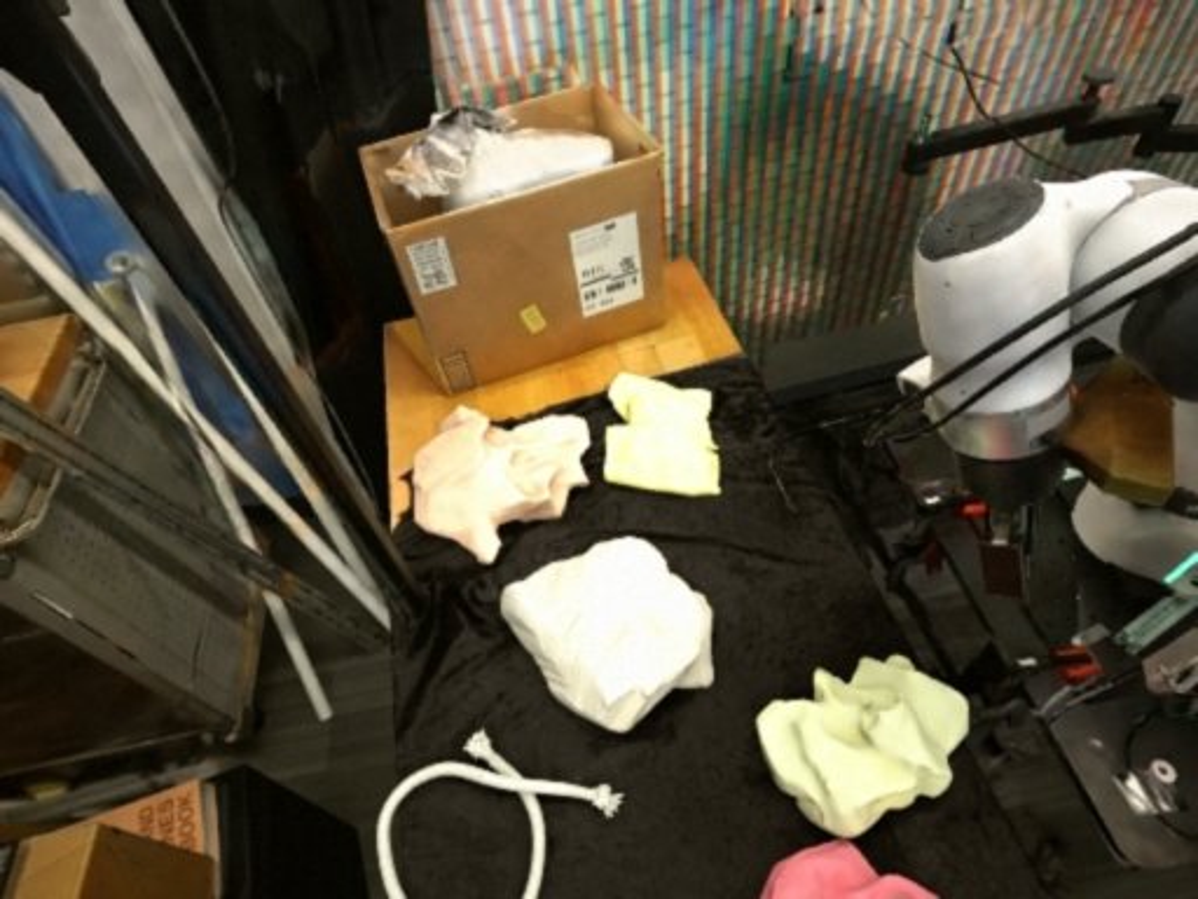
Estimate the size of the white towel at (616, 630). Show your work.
Real size ≈ 19.7 cm
Edge pixels: (541, 671), (692, 590)
Size in pixels = sqrt((692 - 541)^2 + (671 - 590)^2) = 171 px
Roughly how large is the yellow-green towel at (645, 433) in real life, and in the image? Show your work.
Real size ≈ 15.0 cm
Edge pixels: (606, 431), (710, 437)
Size in pixels = sqrt((710 - 606)^2 + (437 - 431)^2) = 104 px
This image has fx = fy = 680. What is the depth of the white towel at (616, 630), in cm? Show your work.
Distance from the camera = focal length * real size / size in pixels = 680 * 19.7 / 171 = 78.3 cm
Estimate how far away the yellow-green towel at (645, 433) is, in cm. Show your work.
Distance from the camera = focal length * real size / size in pixels = 680 * 15.0 / 104 = 98.1 cm
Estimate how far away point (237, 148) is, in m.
1.112
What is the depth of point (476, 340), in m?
1.045
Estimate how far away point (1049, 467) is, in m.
0.499
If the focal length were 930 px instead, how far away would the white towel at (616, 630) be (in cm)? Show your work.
Distance from the camera = focal length * real size / size in pixels = 930 * 19.7 / 171 = 107.1 cm
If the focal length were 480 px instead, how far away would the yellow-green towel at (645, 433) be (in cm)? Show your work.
Distance from the camera = focal length * real size / size in pixels = 480 * 15.0 / 104 = 69.2 cm
